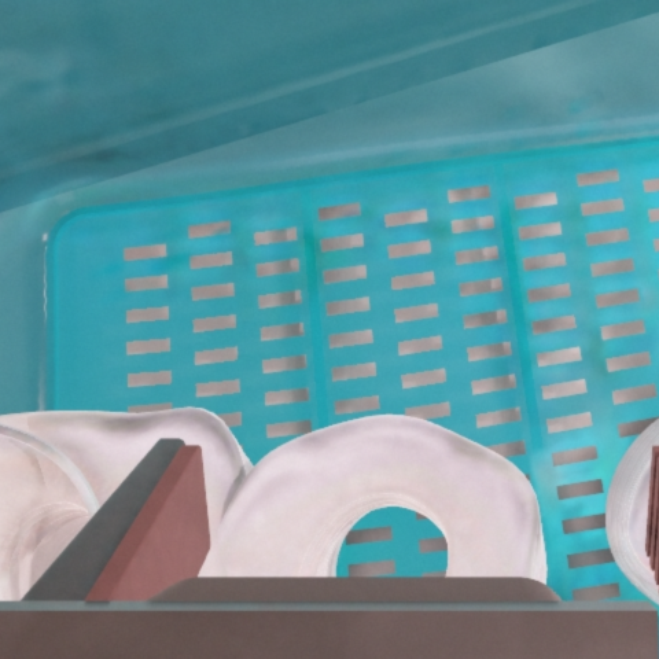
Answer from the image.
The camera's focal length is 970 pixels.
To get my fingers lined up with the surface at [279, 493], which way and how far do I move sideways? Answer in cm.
left 3.7 cm

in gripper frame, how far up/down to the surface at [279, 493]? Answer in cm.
down 3.1 cm

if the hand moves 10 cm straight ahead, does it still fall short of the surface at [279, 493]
no

